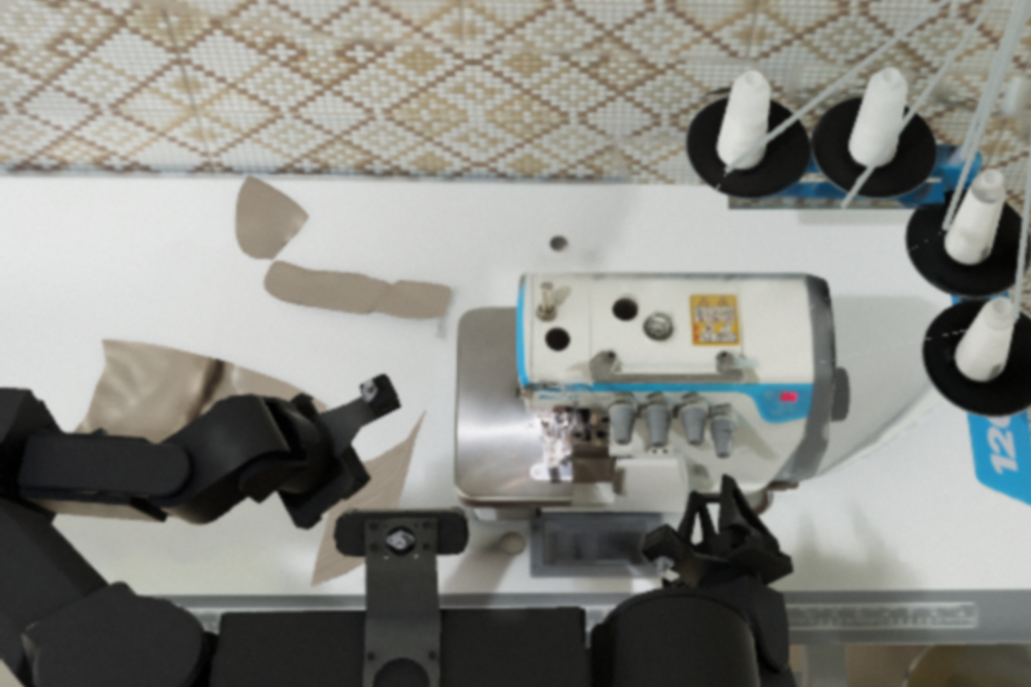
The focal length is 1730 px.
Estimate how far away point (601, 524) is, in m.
1.799
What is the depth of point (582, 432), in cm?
168.4
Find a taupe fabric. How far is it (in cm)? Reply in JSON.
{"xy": [263, 213], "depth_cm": 194.8}
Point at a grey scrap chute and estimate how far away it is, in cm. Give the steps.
Location: (598, 549)
Endpoints: (598, 512), (598, 577)
Size in the image = 577 - 512 = 65 px
True size ~ 7.0 cm
Depth = focal length * true size / size in the image = 1730 * 7.0 / 65 = 186.3 cm
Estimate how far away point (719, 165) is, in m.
1.796
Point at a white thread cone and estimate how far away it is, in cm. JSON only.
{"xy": [983, 346], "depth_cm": 166.4}
